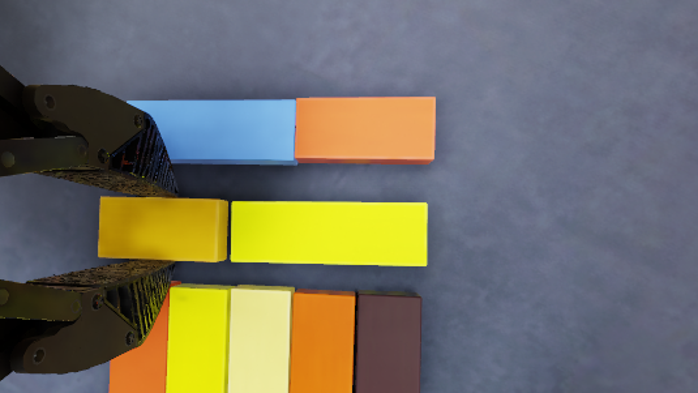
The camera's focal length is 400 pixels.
1. how big is the golden yellow block seen at (157,239) lengthwise
1: 5.9 cm
2: 12.4 cm
1
2. Give the true size of the red-orange block seen at (402,120) along its longest axis.
1: 4.5 cm
2: 6.3 cm
3: 8.9 cm
4: 3.2 cm
2
3. open gripper how much for the golden yellow block seen at (157,239)?
1: 4.6 cm
2: 2.8 cm
3: 1.7 cm
2
4. What's the range from the camera to the orange block seen at (326,312)?
1: 6.5 cm
2: 10.9 cm
3: 30.7 cm
4: 18.3 cm
4
5. To grasp the long yellow block seen at (275,231), what opening width is needed?
1: 1.3 cm
2: 2.8 cm
2
6. Could you tell me the width of the red-orange block seen at (402,120)?
1: 2.9 cm
2: 9.9 cm
3: 5.4 cm
4: 18.3 cm
1
